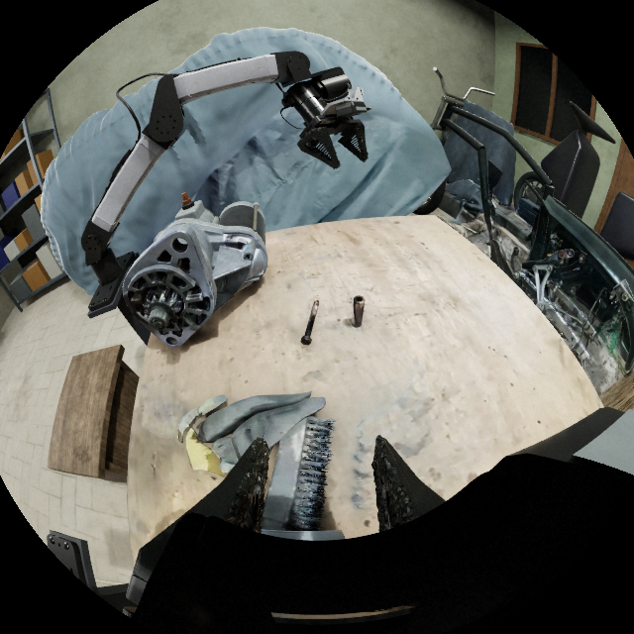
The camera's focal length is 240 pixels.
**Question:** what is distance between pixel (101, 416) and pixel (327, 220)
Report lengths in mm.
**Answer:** 1071 millimeters

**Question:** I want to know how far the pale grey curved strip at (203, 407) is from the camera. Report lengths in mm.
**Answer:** 227 millimeters

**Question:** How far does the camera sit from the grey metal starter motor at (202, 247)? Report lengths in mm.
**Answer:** 266 millimeters

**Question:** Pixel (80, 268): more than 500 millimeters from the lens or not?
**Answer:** yep

